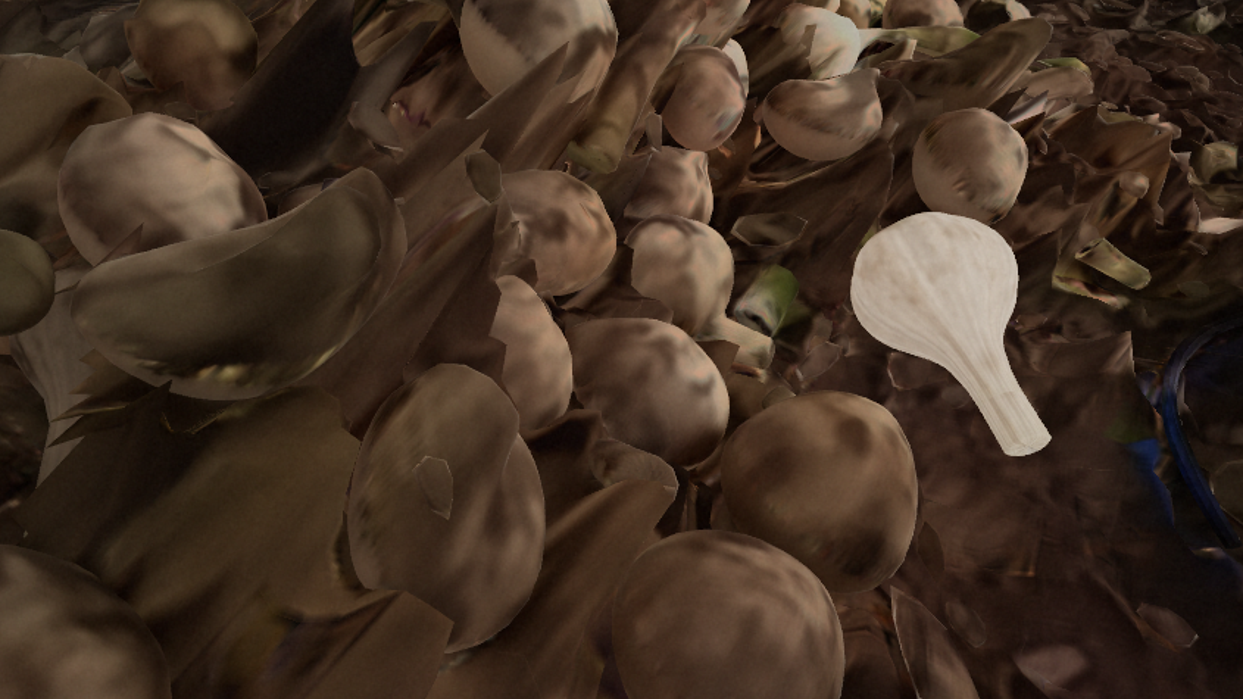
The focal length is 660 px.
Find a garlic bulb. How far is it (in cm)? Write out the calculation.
Position in the image: (708, 658)
Endpoints: (613, 652), (844, 652)
Size in the image = 844 - 613 = 231 px
True size ~ 4.0 cm
Depth = focal length * true size / size in the image = 660 * 4.0 / 231 = 11.4 cm
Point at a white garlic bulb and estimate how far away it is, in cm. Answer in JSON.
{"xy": [958, 303], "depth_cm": 18.5}
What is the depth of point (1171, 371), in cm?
20.3
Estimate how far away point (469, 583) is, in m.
0.111
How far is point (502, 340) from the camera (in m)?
0.150
